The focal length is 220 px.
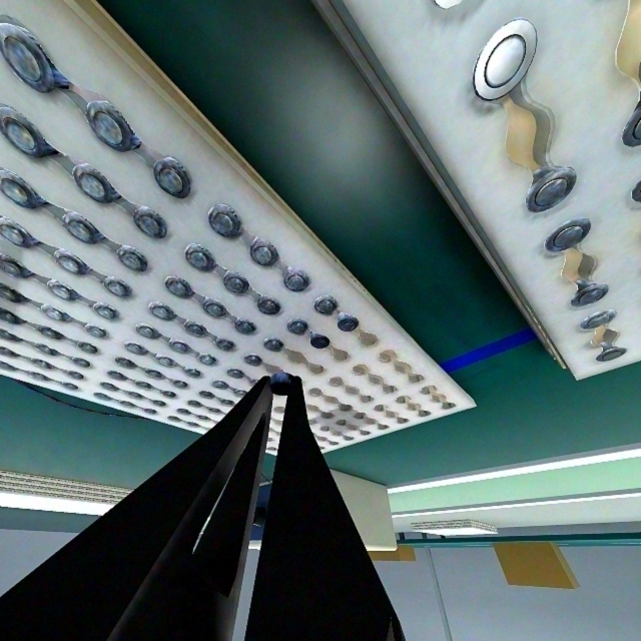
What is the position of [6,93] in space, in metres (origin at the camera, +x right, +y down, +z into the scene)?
(-0.091, -0.066, 0.063)

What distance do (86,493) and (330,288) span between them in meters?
0.71

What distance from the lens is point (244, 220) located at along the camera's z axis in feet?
0.28

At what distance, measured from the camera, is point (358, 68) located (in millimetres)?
64

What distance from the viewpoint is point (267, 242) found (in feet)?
0.30

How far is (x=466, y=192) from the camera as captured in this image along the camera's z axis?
6.7 centimetres

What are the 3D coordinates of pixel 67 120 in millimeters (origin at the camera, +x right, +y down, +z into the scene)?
(-78, -62, 67)

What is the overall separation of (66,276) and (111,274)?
0.075ft

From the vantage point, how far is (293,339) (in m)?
0.13

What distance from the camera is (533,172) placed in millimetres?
67

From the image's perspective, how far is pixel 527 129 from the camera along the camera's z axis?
0.202 ft

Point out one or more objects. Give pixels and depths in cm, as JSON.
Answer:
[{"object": "white rectangular slab", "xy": [390, 365], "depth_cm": 15.0}, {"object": "blue-grey round disc", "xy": [17, 55], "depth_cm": 5.8}]

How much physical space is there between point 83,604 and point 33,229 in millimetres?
130

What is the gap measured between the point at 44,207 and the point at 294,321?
0.361ft

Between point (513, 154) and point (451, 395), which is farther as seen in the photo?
point (451, 395)

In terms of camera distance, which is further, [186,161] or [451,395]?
[451,395]

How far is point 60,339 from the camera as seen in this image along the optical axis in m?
0.14

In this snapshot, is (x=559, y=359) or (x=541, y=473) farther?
(x=541, y=473)
